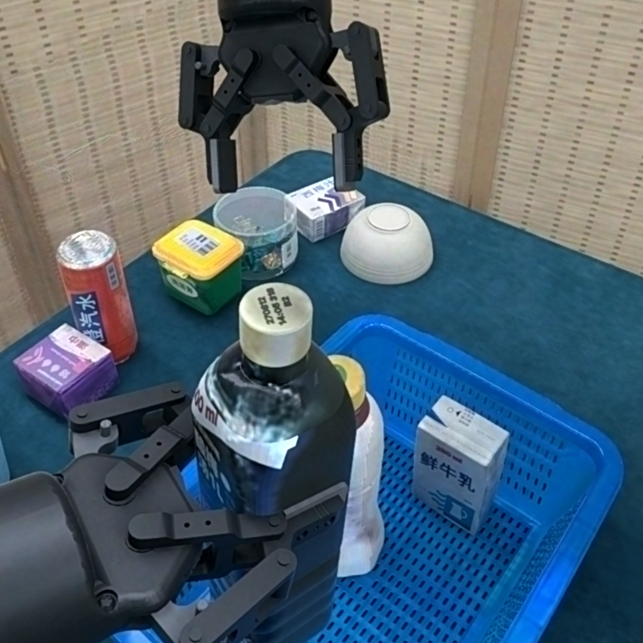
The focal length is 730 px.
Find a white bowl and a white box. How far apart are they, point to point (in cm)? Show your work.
White bowl: pixel (382, 239), depth ≈ 86.7 cm
White box: pixel (463, 485), depth ≈ 59.7 cm
Difference across the image ≈ 20.8 cm
Depth difference = 86.7 - 59.7 = 27.0 cm
Straight-line distance = √(difference across the image² + depth difference²) = √(20.8² + 27.0²) = 34.1 cm
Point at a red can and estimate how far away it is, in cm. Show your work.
Location: (92, 285)
Edge pixels: (71, 307), (126, 290)
Size in the image = √((126 - 71)² + (307 - 290)²) = 58 px
Physical size ≈ 5.5 cm
Depth = focal length · physical size / size in the image = 730 · 5.5 / 58 = 69.2 cm
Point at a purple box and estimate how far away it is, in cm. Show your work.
Location: (89, 377)
Edge pixels: (33, 397), (103, 346)
Size in the image = √((103 - 33)² + (397 - 346)²) = 87 px
Physical size ≈ 8.8 cm
Depth = focal length · physical size / size in the image = 730 · 8.8 / 87 = 73.8 cm
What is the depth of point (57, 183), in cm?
133.7
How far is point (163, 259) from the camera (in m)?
0.808
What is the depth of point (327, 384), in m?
0.321
